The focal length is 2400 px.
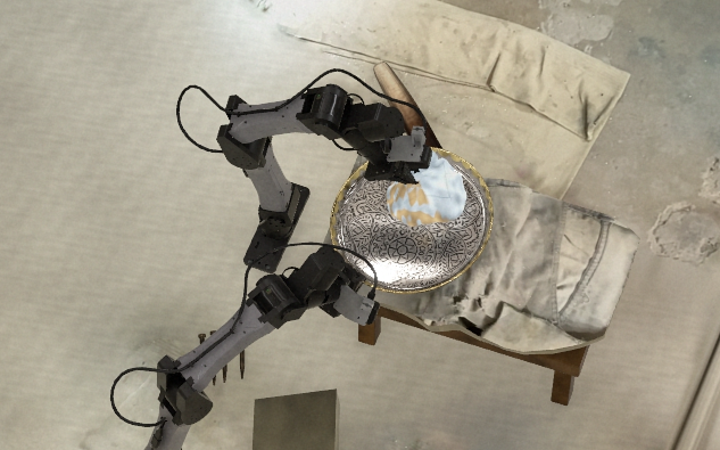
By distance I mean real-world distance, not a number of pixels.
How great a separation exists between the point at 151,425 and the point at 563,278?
0.815 metres

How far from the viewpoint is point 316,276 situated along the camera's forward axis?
4.274 m

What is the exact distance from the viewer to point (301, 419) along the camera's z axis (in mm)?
4614

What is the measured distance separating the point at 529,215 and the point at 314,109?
1.602 feet

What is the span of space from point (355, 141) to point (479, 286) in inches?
14.28

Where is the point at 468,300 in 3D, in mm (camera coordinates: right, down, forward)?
(200, 139, 4453)

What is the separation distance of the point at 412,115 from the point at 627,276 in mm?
672

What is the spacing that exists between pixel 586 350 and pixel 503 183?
352 mm

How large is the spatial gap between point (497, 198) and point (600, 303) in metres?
0.280

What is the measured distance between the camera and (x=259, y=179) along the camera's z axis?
462.7 cm

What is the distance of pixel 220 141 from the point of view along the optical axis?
446.8 cm

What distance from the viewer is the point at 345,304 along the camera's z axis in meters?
4.391

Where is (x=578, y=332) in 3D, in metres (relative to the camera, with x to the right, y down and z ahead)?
(0.403, 0.197, 4.433)

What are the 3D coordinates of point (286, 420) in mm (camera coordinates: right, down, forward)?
(-142, 376, 4615)

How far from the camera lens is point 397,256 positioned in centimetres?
451.1

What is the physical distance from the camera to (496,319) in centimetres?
445.0

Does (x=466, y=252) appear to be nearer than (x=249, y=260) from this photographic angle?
Yes

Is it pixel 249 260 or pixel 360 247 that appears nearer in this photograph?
pixel 360 247

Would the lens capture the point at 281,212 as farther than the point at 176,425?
Yes

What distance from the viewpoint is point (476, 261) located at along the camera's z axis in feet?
14.707

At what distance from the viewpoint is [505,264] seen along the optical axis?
4486 mm
